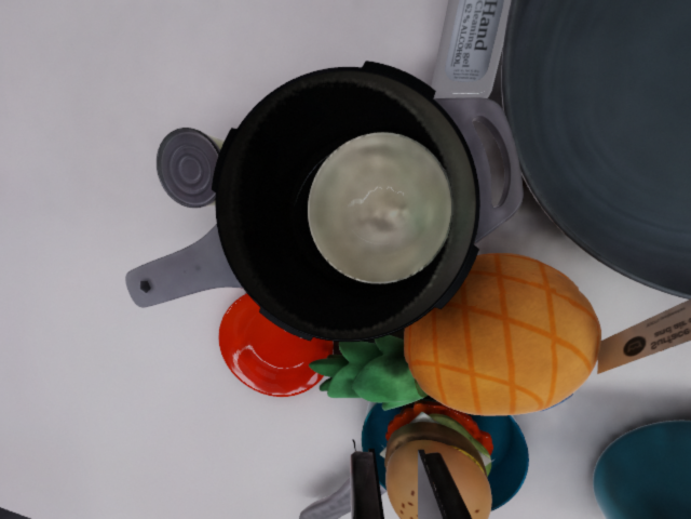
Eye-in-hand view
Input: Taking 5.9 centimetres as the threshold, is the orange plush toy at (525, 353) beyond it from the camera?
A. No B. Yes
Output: B
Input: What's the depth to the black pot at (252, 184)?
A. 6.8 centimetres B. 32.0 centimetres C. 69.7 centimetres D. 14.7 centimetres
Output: D
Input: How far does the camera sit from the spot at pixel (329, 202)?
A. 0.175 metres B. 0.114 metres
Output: A
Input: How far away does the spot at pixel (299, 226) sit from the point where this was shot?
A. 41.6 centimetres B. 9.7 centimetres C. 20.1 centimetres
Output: C
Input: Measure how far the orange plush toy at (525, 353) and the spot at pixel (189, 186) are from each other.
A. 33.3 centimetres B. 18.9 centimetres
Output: B
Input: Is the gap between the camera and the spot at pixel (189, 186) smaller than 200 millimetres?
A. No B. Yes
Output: B
